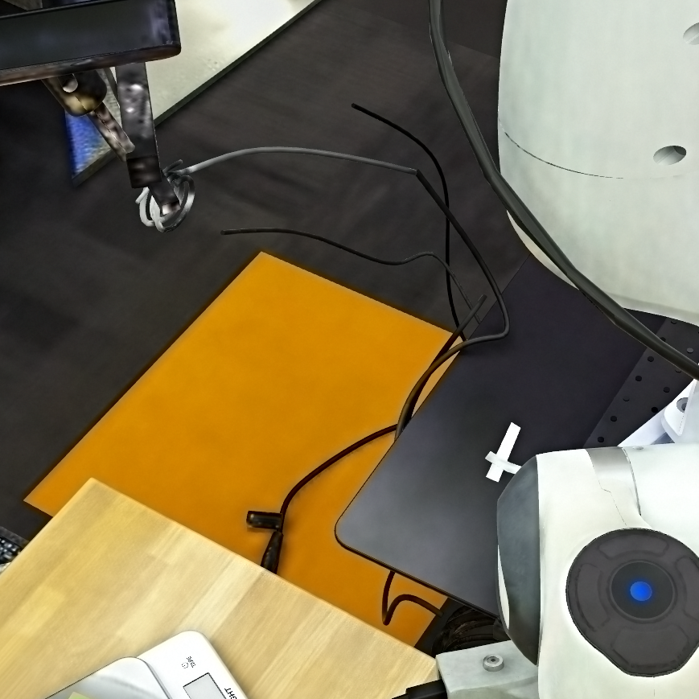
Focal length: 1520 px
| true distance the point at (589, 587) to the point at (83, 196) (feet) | 7 |
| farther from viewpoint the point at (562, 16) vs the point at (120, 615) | point at (120, 615) |
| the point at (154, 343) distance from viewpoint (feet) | 8 |
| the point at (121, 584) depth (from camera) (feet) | 4 |
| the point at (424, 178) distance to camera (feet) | 4 |
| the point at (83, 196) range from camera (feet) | 9 |
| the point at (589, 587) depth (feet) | 2 |
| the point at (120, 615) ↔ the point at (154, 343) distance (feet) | 4 |
